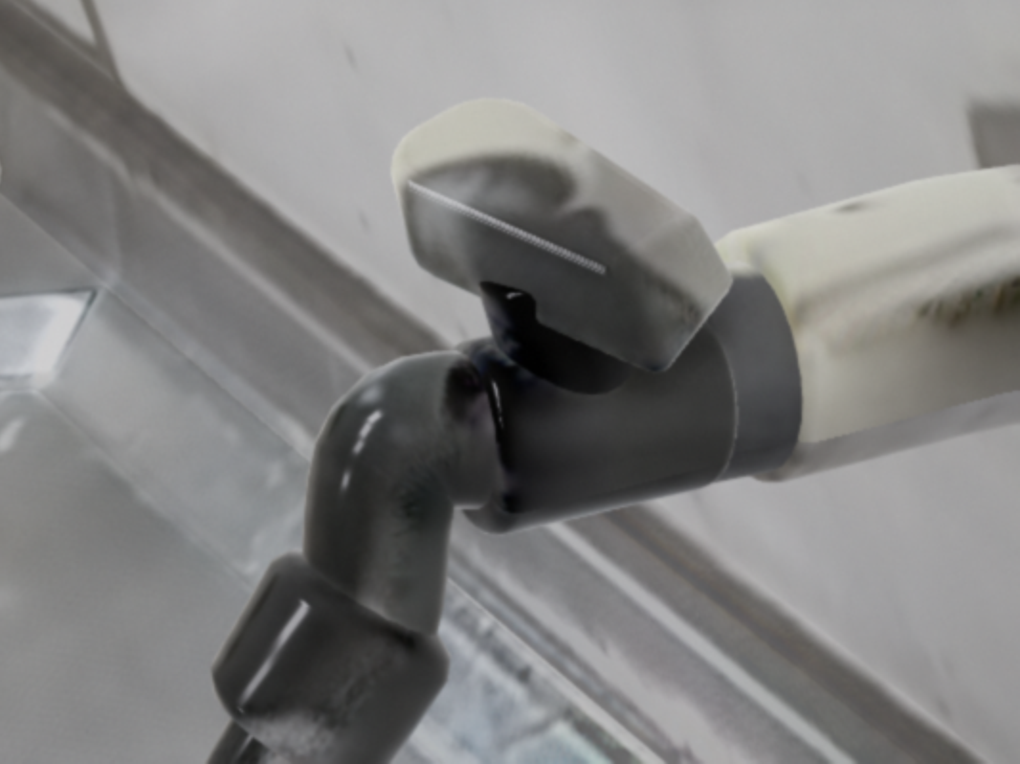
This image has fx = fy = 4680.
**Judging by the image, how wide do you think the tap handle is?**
It's about 20 mm across.

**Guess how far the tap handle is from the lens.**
Its depth is about 542 mm.

